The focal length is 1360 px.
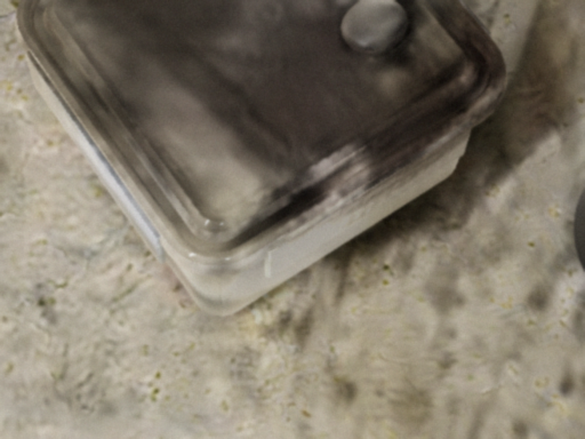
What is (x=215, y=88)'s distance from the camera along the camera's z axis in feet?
1.36

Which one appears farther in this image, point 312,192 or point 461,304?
point 461,304

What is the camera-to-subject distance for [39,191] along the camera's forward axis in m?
0.48

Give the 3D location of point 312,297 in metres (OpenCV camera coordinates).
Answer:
(0.007, 0.027, 0.464)

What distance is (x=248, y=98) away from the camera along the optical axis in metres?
0.41

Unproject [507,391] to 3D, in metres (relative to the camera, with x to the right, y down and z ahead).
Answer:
(0.072, 0.057, 0.452)

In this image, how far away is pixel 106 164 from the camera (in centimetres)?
40.5

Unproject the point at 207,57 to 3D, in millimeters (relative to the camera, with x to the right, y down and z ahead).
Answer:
(-26, -50, 418)

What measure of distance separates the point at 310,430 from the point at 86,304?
0.09 m

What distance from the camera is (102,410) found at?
44.6 cm

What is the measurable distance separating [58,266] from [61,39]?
8.6 cm

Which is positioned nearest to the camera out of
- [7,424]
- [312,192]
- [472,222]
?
[312,192]

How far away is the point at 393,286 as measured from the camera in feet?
1.53

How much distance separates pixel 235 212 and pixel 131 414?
90 millimetres

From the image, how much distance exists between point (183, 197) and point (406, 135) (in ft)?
0.23

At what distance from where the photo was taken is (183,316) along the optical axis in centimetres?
46.0

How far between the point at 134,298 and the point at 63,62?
8.8 cm

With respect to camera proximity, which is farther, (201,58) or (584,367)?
(584,367)

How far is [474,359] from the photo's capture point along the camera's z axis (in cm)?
45.6

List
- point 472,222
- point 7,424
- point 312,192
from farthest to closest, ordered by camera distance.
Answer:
point 472,222 → point 7,424 → point 312,192

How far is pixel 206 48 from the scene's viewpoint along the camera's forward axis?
41.9cm

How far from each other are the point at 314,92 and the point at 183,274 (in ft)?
0.24

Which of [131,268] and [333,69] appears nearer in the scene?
[333,69]
